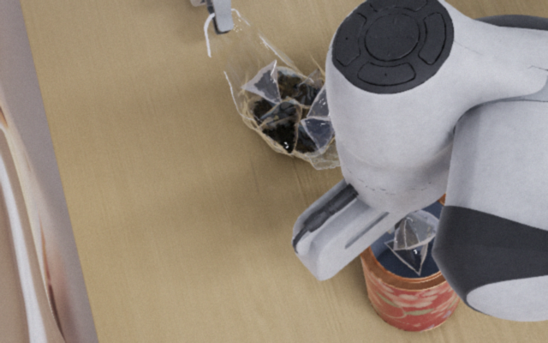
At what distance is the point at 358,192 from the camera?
629 millimetres

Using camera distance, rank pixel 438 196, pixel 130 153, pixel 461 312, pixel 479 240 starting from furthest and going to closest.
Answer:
1. pixel 130 153
2. pixel 461 312
3. pixel 438 196
4. pixel 479 240

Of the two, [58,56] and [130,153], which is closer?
[130,153]

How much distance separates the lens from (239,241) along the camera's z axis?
3.274 feet

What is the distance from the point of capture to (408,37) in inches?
19.20

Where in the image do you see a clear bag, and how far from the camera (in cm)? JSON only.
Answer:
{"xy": [242, 68], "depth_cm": 102.3}

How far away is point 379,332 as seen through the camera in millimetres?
933

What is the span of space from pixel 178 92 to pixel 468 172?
2.092 ft

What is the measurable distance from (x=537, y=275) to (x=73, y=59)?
0.805 m

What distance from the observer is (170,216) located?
1.023 metres

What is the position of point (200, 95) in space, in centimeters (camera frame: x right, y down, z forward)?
(-9.1, -9.5, 108.0)

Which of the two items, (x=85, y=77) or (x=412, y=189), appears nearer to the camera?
(x=412, y=189)

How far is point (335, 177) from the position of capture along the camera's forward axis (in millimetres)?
1010

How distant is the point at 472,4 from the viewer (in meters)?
1.071

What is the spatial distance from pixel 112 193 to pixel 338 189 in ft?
1.526

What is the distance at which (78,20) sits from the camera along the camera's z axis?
3.785ft

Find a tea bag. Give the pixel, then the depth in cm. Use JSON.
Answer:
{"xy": [285, 74], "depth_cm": 100.2}

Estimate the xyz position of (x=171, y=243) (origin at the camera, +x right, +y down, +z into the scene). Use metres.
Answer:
(-0.119, 0.084, 1.009)

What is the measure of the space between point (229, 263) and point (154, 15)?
35.9 centimetres
